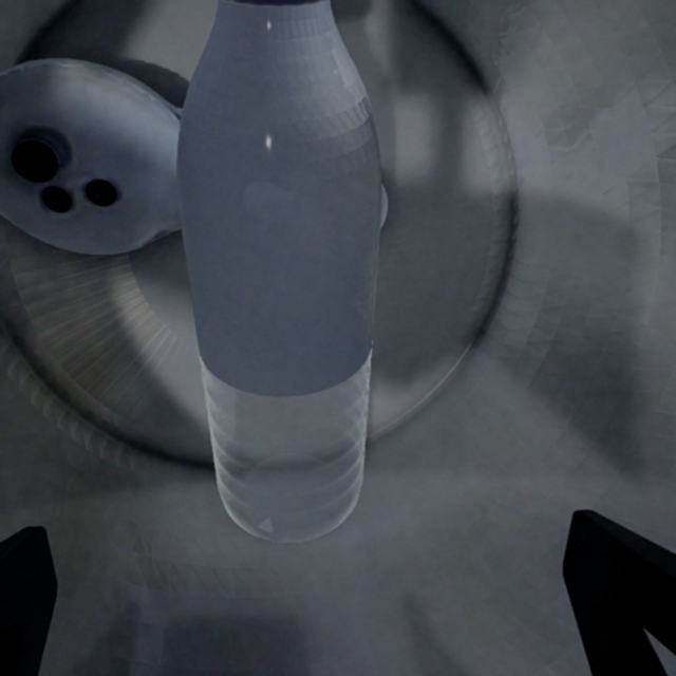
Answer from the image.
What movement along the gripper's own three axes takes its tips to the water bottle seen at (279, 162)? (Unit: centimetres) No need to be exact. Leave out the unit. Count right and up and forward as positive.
(-1, 5, 8)
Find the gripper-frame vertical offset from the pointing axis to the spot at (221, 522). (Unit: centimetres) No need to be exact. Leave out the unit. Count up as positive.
-11
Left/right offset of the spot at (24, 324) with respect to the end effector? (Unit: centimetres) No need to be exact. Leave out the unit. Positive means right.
-11
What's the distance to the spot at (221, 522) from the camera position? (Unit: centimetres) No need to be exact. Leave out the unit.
28
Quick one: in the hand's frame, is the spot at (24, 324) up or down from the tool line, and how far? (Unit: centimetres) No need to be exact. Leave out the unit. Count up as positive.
-3
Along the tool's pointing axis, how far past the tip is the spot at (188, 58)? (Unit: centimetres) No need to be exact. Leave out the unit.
18
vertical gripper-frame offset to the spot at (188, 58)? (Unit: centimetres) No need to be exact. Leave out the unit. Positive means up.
7
